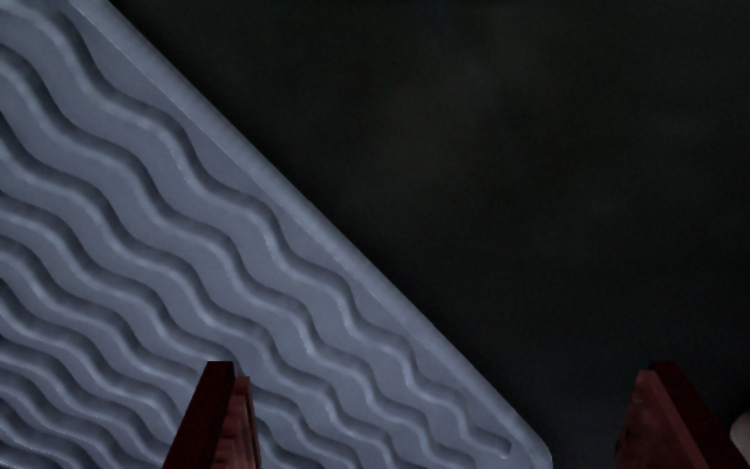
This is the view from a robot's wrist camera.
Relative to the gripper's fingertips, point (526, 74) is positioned 1.8 centimetres to the right, 4.4 centimetres up and 4.2 centimetres forward.
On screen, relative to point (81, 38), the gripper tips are lower.
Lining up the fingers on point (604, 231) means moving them 4.0 centimetres to the right and 0.9 centimetres up.
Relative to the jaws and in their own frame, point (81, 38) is 6.2 centimetres to the left, 5.2 centimetres up and 3.9 centimetres forward.
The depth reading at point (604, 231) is 13.2 centimetres.
